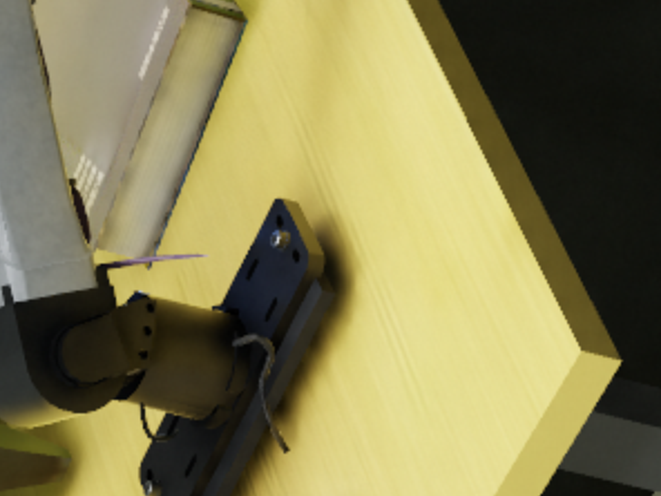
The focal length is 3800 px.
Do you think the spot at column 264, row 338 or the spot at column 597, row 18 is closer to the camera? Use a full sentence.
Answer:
Weighing the spot at column 264, row 338 against the spot at column 597, row 18 for camera distance, the nearer is the spot at column 264, row 338.
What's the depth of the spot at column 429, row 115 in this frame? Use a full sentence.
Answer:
In this image, the depth of the spot at column 429, row 115 is roughly 2.06 metres.
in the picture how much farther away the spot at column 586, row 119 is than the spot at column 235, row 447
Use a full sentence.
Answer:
The depth offset of the spot at column 586, row 119 relative to the spot at column 235, row 447 is 0.82 metres.
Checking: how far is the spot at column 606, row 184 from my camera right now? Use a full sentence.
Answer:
The distance between the camera and the spot at column 606, row 184 comes out to 2.98 metres.
